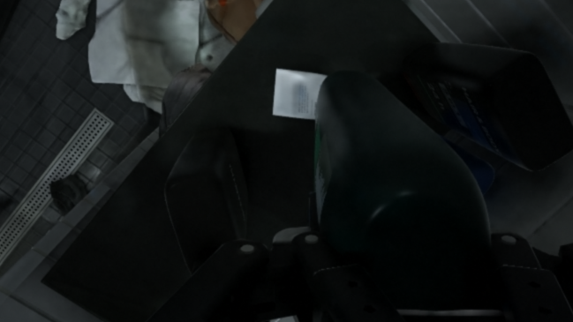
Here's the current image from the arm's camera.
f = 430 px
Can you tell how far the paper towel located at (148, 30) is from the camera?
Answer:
The camera is 47.2 in from the paper towel located at (148, 30).
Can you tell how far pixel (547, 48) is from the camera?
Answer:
The camera is 10.5 in from pixel (547, 48).
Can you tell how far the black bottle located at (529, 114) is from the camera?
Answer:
The camera is 10.0 in from the black bottle located at (529, 114).
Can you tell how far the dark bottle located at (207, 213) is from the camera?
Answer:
The camera is 11.2 in from the dark bottle located at (207, 213).
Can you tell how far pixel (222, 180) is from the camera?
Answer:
The camera is 11.4 in from pixel (222, 180).
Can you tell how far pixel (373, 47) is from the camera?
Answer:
The camera is 15.7 in from pixel (373, 47).
